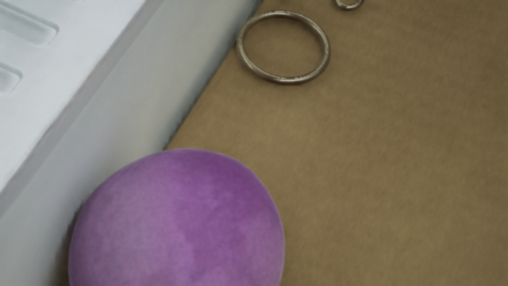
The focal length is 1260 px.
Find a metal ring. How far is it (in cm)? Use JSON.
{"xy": [328, 48], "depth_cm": 46.7}
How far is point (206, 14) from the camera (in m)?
0.43
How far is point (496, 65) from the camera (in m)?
0.47
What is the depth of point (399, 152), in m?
0.44
